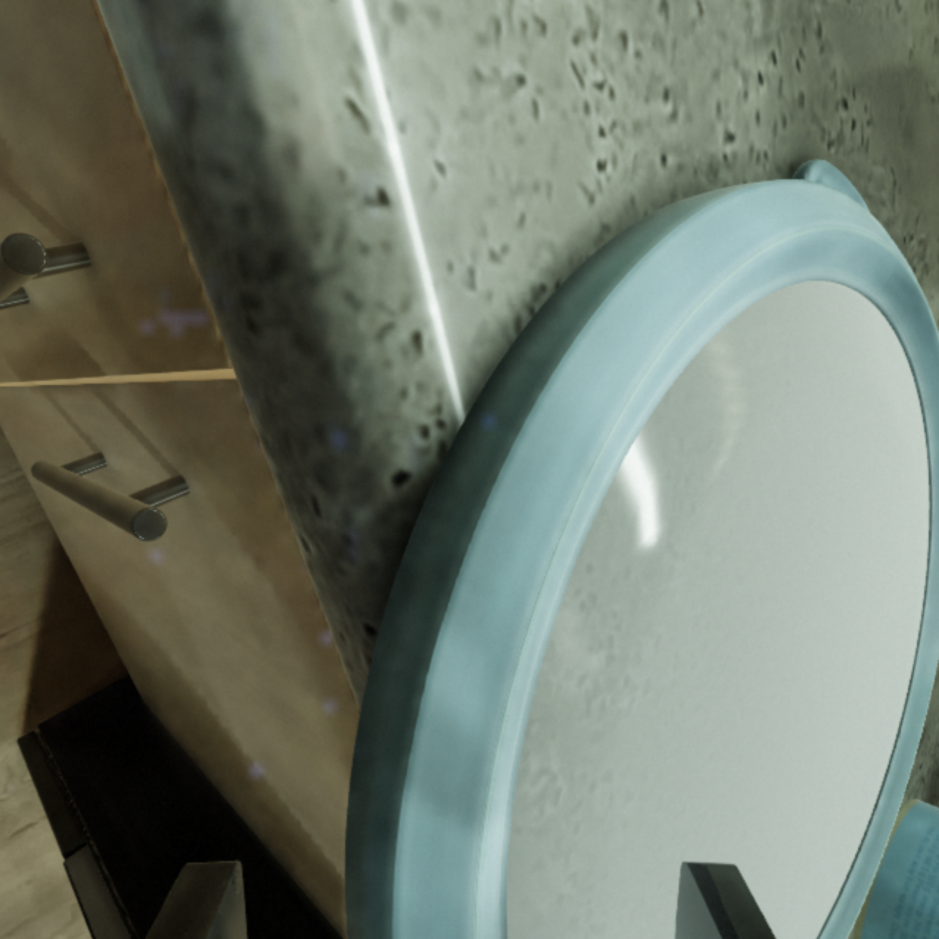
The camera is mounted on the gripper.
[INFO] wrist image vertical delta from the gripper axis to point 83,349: 9.1 cm up
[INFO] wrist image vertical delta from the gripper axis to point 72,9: 16.6 cm up
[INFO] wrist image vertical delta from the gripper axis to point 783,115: 13.1 cm up
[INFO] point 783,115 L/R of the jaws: Right
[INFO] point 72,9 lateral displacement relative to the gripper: 9.4 cm left
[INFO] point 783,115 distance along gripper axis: 6.7 cm
